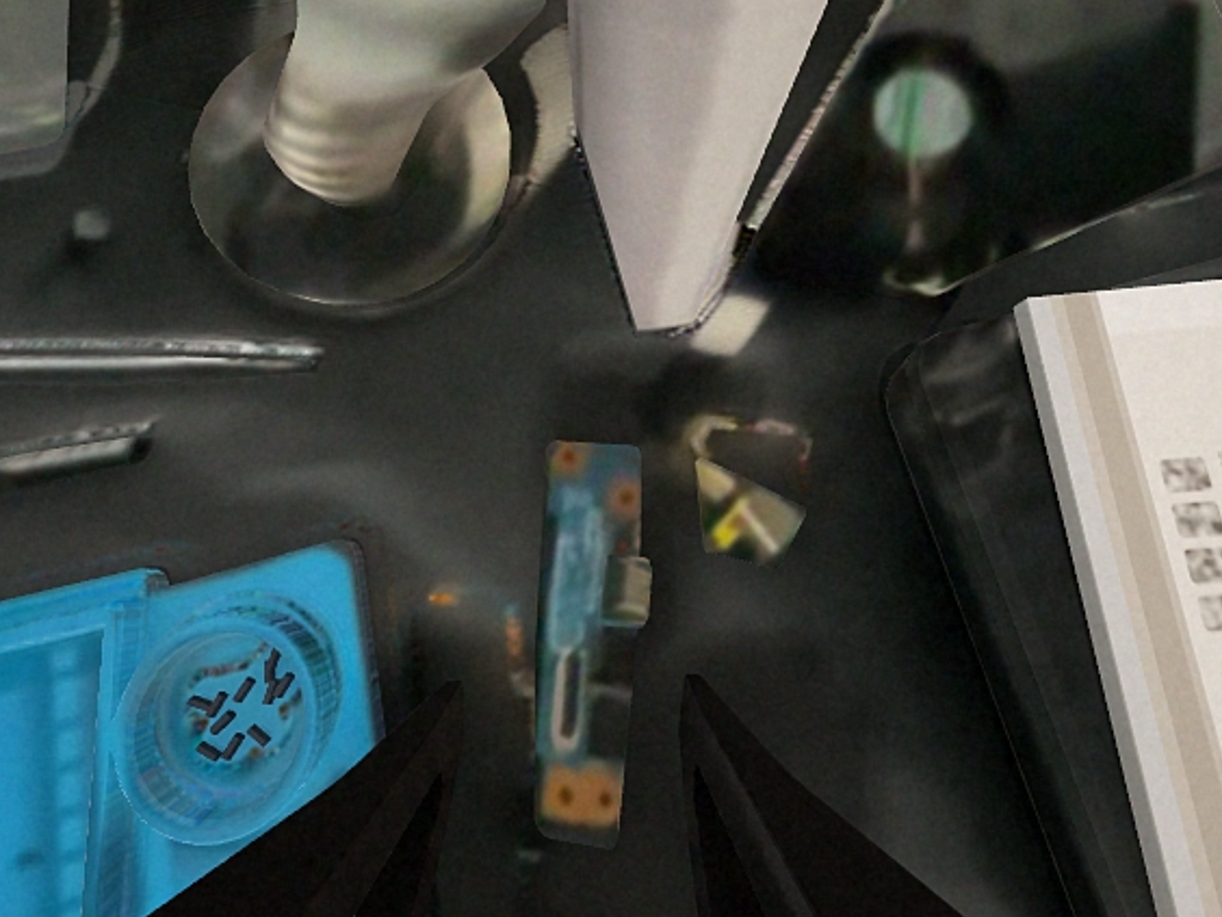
> Looking at the picture, what's the actual width of the small circuit board @ (x=583, y=560)? Measure in inches. Answer in JSON.
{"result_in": 0.8}
> Determine the length of the small circuit board @ (x=583, y=560). Measure in inches. Answer in JSON.
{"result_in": 3.1}
> I want to know how far the small circuit board @ (x=583, y=560) is from the camera. Measure in inches. Answer in JSON.
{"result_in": 4.6}
